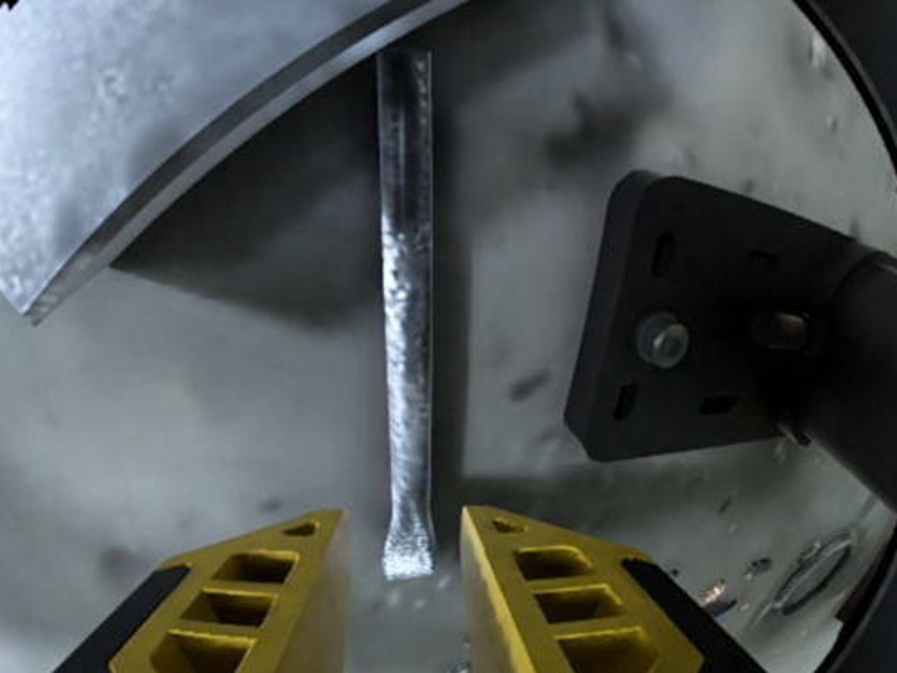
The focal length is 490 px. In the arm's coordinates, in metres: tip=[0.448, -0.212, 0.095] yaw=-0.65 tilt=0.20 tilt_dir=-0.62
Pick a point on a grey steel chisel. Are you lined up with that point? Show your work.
Grey steel chisel: pixel (409, 291)
Where the gripper would land: (385, 457)
Error right in the picture ≈ 0.005 m
Error up in the picture ≈ 0.044 m
Picture right, in the arm's axes = (cos(yaw), sin(yaw)) = (cos(-0.65), sin(-0.65)) = (0.796, -0.605)
Picture up, in the arm's axes = (-sin(yaw), cos(yaw)) = (0.605, 0.796)
Move = error right * picture right + error up * picture up = 0.005 * (0.796, -0.605) + 0.044 * (0.605, 0.796) = (0.031, 0.032) m
Target = tip + move = (0.448, -0.212) + (0.031, 0.032) = (0.479, -0.180) m
Distance to move = sqrt(0.031^2 + 0.032^2) = 0.045 m
Lined up (within 0.02 m)? 0.045 >= 0.02, so no
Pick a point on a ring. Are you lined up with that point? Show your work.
Ring: pixel (815, 560)
Where the gripper would land: (385, 457)
Error right in the picture ≈ 0.270 m
Error up in the picture ≈ -0.136 m
Picture right, in the arm's axes = (cos(yaw), sin(yaw)) = (cos(-0.65), sin(-0.65)) = (0.796, -0.605)
Picture up, in the arm's axes = (-sin(yaw), cos(yaw)) = (0.605, 0.796)
Move = error right * picture right + error up * picture up = 0.270 * (0.796, -0.605) + (-0.136) * (0.605, 0.796) = (0.133, -0.272) m
Target = tip + move = (0.448, -0.212) + (0.133, -0.272) = (0.581, -0.484) m
Distance to move = sqrt(0.133^2 + (-0.272)^2) = 0.303 m
Lined up (within 0.02 m)? 0.303 >= 0.02, so no
